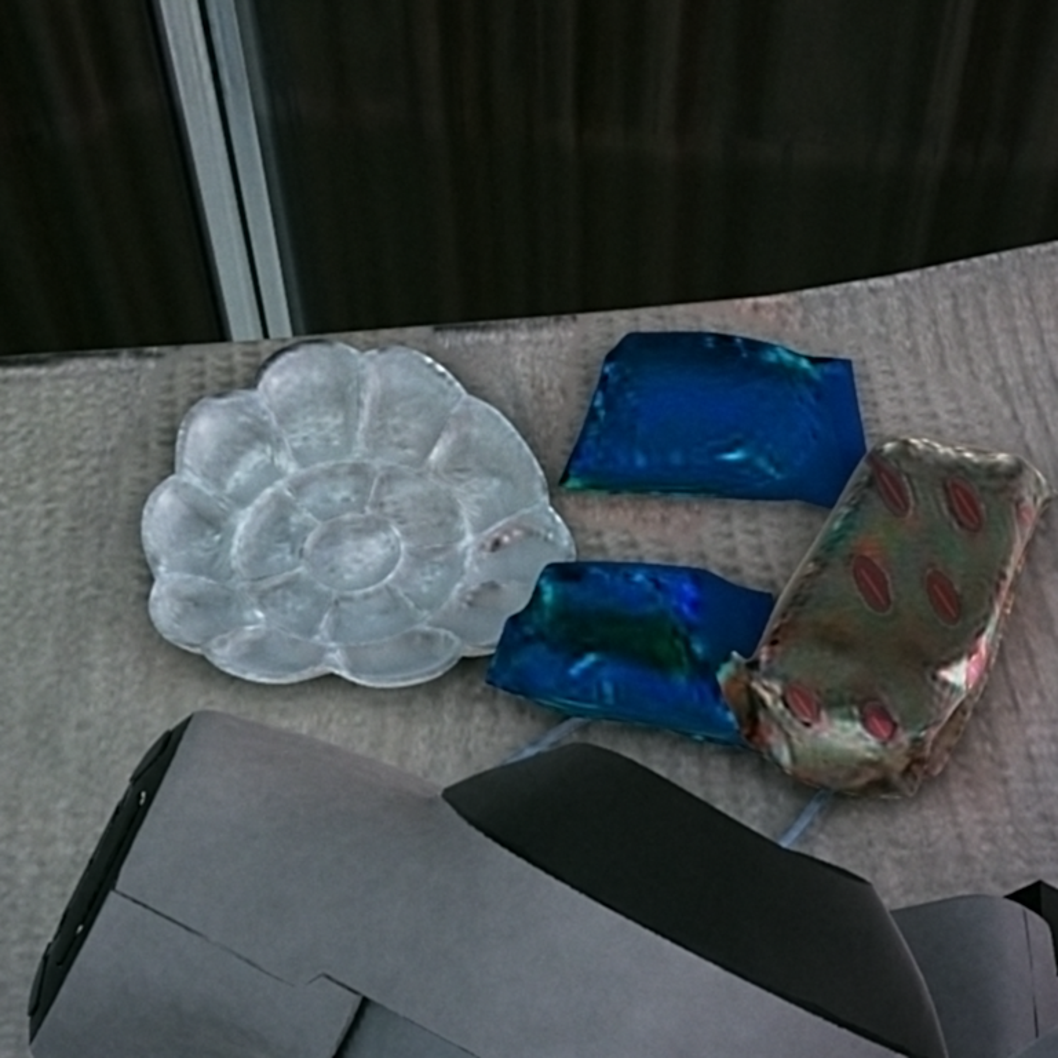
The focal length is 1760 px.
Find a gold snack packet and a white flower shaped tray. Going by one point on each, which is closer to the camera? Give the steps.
Gold snack packet: pixel (868, 715), depth ≈ 61.9 cm
White flower shaped tray: pixel (252, 548), depth ≈ 70.8 cm
Depths: 61.9 < 70.8
Answer: gold snack packet
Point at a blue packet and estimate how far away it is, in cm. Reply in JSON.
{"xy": [661, 650], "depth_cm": 65.1}
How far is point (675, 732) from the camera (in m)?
0.652
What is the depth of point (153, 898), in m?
0.306
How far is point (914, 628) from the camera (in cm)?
63.9
